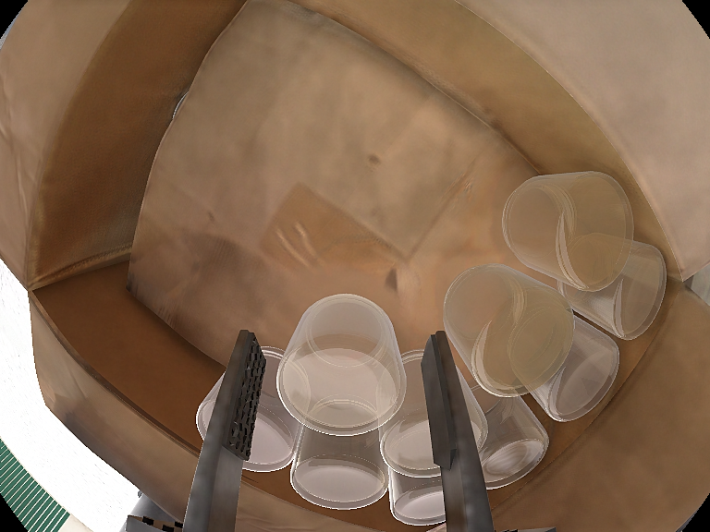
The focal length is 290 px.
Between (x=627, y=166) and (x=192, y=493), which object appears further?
(x=627, y=166)

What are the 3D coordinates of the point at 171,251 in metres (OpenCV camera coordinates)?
(-0.132, -0.010, 0.180)

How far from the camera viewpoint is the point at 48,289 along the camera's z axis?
0.12m

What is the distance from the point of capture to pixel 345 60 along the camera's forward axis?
0.466ft

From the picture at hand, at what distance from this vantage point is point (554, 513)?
110 millimetres

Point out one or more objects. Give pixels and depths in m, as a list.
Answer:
- jar (574, 208): 0.100 m

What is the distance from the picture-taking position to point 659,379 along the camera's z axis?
9.8cm

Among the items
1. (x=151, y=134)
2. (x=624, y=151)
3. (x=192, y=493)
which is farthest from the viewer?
(x=151, y=134)

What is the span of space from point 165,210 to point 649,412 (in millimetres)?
350

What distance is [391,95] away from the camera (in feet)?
0.49

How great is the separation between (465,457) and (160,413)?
168 mm

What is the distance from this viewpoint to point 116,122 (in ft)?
0.40

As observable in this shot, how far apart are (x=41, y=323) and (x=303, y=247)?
0.655ft

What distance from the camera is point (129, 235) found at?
0.22 metres

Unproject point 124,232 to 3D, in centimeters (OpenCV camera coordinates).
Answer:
(-21.0, -3.1, 20.5)

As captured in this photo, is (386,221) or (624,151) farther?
(386,221)

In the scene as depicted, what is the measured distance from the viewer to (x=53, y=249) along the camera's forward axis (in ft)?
0.40
